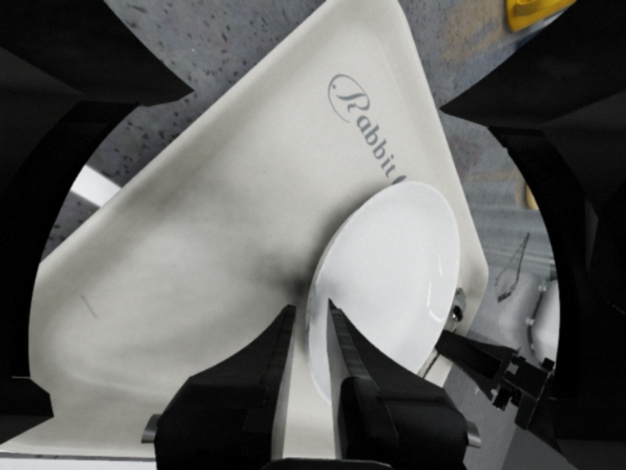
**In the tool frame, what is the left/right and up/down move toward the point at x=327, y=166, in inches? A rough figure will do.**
0 in to the right, then 4 in up.

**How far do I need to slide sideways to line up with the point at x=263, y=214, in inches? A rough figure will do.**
1 in to the left.

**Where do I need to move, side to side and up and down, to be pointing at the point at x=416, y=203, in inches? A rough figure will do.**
4 in to the right, then 3 in up.

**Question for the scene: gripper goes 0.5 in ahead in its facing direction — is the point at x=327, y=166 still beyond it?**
Yes.

